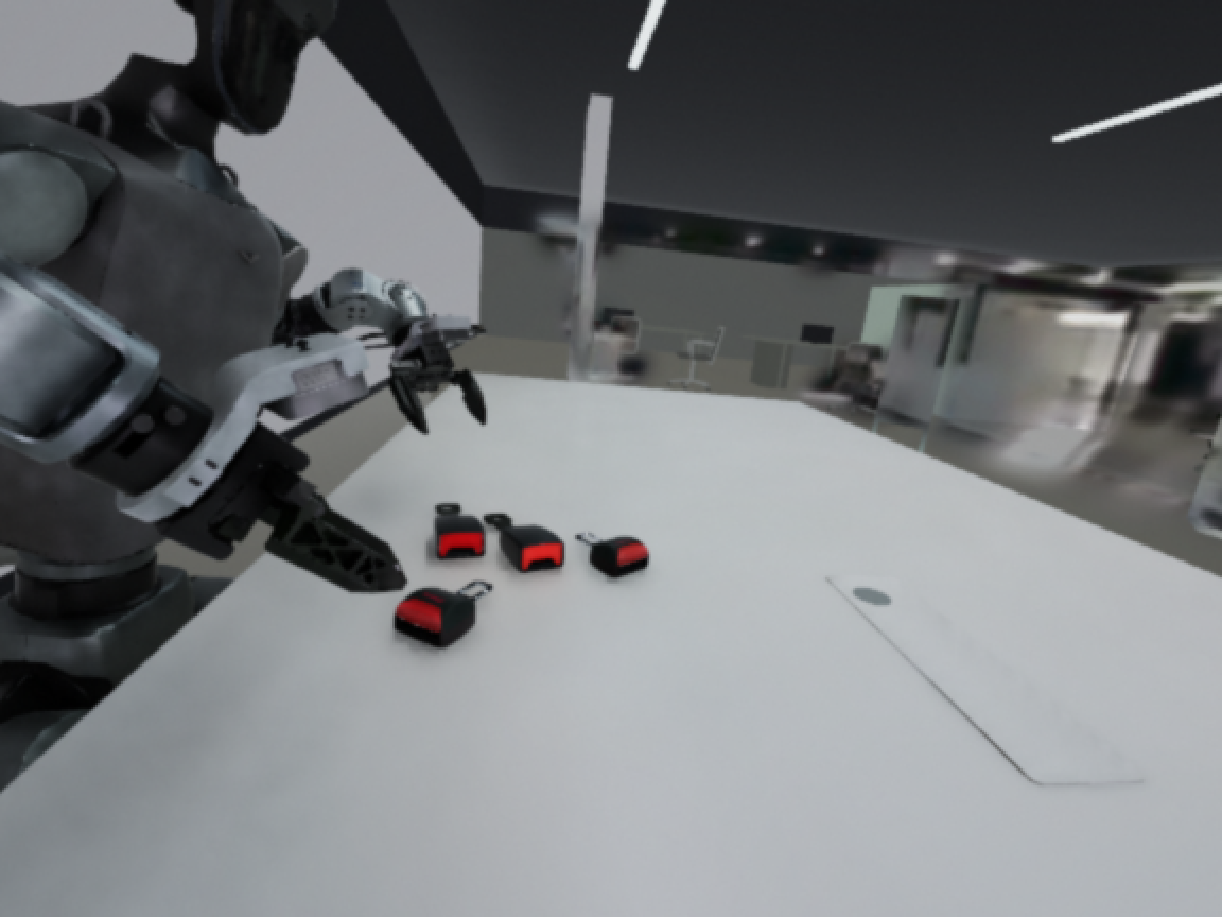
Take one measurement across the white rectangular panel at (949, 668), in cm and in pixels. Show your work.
Actual size: about 28.8 cm
Edge pixels: (831, 575), (1094, 783)
Apparent size = sqrt((1094 - 831)^2 + (783 - 575)^2) = 335 px
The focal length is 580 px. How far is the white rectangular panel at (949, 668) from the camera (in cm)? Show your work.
Distance = focal length * actual size / apparent size = 580 * 28.8 / 335 = 49.9 cm
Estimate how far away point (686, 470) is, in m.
1.045
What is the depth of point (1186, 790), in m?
0.387
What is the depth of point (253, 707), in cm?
37.3
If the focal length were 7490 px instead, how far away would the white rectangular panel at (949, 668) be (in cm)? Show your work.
Distance = focal length * actual size / apparent size = 7490 * 28.8 / 335 = 643.9 cm
